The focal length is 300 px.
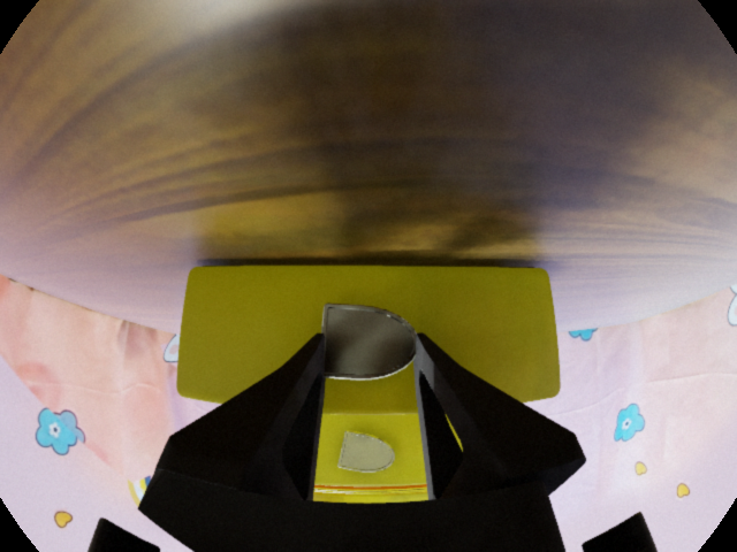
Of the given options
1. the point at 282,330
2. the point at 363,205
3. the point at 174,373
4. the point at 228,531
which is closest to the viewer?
the point at 228,531

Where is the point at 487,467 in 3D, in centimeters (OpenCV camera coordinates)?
(2.2, 3.6, 4.4)

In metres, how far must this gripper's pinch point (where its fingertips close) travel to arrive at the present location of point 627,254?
0.149

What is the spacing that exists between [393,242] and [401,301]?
0.027m

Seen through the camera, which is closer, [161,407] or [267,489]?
[267,489]

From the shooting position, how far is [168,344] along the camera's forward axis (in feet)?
1.712

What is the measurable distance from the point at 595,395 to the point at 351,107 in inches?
25.58

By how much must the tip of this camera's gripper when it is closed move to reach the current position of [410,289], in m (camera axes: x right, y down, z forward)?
(0.018, -0.022, 0.012)

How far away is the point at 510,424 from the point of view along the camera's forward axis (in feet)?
0.163

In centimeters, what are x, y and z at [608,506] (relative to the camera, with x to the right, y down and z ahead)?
(53.6, 51.5, 35.6)

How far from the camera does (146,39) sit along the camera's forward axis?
30 mm

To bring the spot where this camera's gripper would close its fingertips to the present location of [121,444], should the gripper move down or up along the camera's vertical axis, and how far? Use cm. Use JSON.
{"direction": "down", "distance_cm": 26.6}

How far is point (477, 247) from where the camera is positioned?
4.76 inches

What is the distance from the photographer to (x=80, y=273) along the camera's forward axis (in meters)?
0.152

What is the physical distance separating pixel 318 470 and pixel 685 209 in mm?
271

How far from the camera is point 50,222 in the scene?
8.1cm

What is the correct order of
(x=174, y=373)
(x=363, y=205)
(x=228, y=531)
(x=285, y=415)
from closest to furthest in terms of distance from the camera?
1. (x=228, y=531)
2. (x=285, y=415)
3. (x=363, y=205)
4. (x=174, y=373)

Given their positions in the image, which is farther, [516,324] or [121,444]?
[121,444]

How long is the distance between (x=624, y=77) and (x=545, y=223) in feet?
0.223

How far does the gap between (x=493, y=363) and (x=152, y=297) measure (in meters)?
0.267

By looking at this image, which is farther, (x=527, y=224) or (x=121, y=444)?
(x=121, y=444)

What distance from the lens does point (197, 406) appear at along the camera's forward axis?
1.574 ft

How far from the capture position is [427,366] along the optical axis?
9.1 centimetres

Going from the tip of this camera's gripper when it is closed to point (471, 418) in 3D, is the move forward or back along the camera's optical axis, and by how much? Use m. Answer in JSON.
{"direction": "back", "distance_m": 0.063}

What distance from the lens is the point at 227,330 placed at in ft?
0.400

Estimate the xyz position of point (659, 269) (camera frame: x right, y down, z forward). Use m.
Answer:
(0.213, -0.005, 0.142)

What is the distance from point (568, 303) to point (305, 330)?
0.240 m
